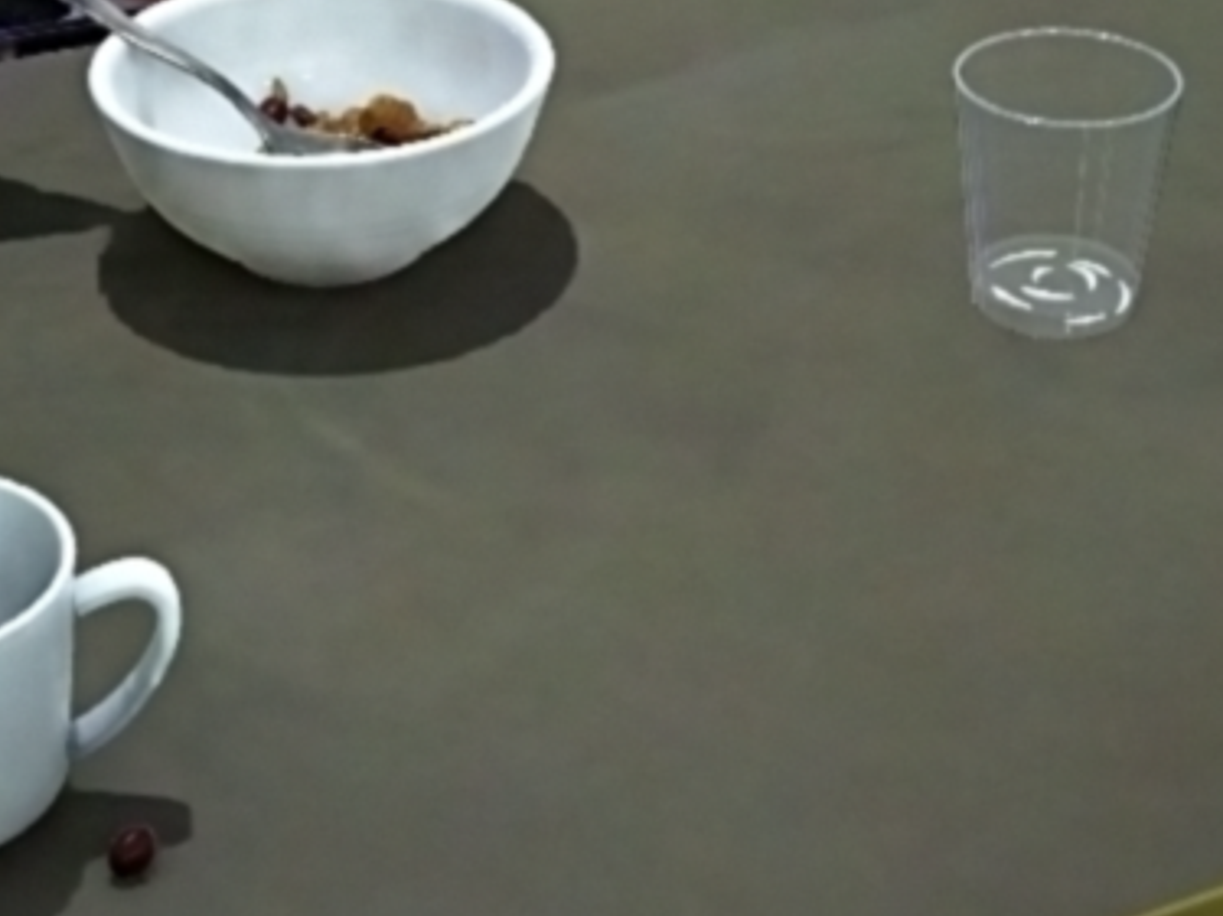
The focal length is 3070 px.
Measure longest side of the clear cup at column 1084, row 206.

About 4.3 inches

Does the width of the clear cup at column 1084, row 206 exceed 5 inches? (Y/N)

N

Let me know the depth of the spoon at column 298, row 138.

About 43.5 inches

